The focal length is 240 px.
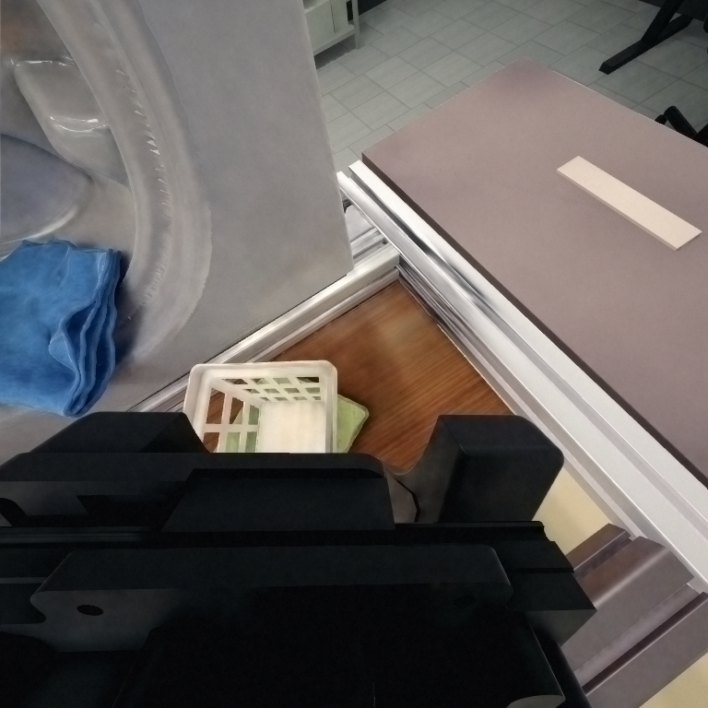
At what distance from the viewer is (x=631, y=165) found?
15.90 inches

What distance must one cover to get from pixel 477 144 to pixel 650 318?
41.6cm

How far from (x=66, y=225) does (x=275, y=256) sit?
6.50 inches

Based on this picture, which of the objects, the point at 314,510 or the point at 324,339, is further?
the point at 324,339

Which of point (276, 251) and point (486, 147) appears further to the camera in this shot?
point (486, 147)

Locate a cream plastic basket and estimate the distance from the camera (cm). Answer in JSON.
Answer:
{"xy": [289, 430], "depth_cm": 20.6}

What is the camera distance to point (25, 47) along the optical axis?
114 mm

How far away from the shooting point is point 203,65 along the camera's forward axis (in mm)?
80

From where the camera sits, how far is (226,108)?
9.1 centimetres

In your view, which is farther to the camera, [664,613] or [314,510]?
[664,613]

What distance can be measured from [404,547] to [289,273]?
0.175 meters

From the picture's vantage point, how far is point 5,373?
0.129 meters

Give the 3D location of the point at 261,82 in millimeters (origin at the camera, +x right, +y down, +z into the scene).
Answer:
(-35, -102, 90)

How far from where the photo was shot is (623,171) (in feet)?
1.319

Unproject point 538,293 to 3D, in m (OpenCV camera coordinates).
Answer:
(0.274, -0.090, 0.357)

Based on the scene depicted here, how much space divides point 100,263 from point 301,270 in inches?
4.60

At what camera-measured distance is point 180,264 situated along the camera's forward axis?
0.138m

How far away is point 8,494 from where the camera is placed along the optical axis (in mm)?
34
